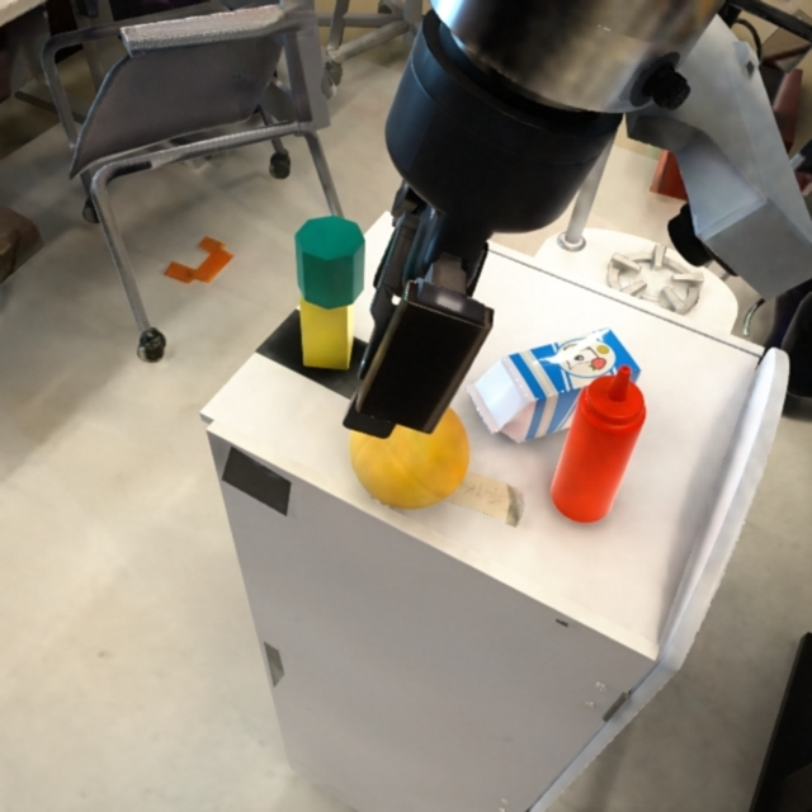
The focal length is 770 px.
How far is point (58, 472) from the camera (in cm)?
140.3
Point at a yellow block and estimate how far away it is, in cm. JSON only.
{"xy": [334, 331], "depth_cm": 48.0}
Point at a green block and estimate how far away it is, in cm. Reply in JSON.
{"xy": [333, 272], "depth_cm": 43.5}
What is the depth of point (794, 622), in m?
1.303
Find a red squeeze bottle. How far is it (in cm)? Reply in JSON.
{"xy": [598, 463], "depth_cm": 40.4}
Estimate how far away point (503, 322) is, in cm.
54.4
